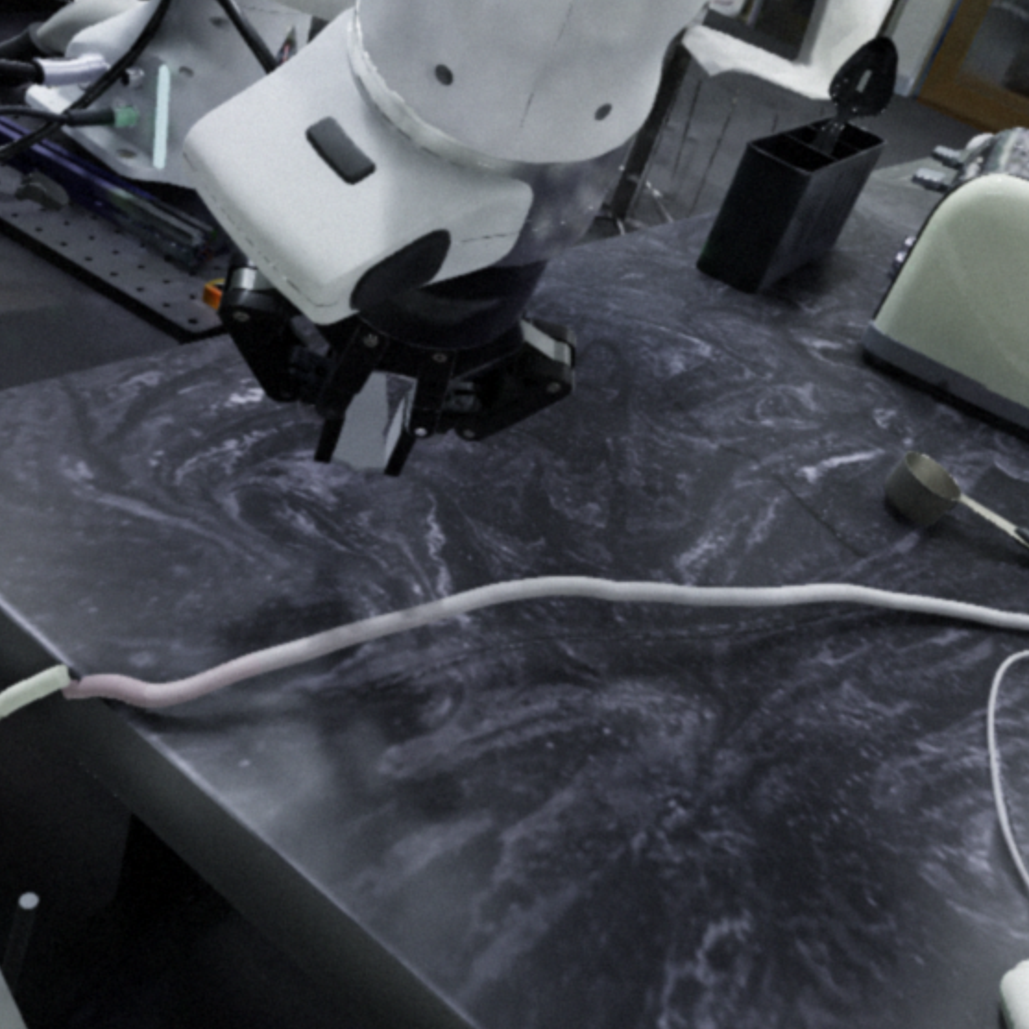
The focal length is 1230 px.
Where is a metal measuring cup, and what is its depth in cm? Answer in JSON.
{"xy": [926, 477], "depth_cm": 78.6}
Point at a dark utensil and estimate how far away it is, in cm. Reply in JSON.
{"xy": [876, 78], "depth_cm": 113.0}
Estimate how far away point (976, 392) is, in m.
0.94
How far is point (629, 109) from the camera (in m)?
0.33
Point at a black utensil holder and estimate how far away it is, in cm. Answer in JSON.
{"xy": [773, 222], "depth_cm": 99.0}
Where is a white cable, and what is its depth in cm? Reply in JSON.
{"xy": [276, 660], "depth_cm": 45.6}
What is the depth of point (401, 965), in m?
0.39
